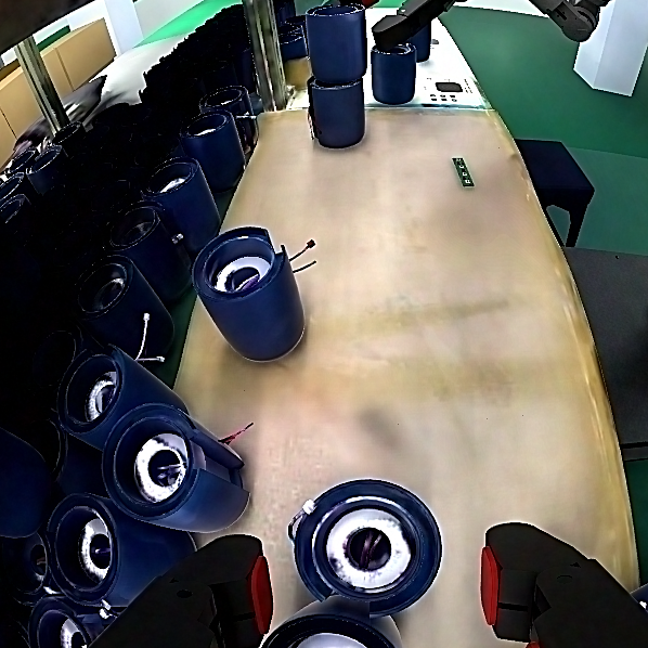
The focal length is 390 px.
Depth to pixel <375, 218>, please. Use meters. approximately 0.509 meters
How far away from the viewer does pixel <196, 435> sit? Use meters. approximately 0.268 meters
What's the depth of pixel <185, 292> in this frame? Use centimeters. approximately 51.1 centimeters
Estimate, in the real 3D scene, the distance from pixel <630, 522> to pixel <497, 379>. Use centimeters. approximately 20.6 centimeters
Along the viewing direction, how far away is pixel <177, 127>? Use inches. approximately 21.9 inches
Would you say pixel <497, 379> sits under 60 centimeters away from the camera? yes
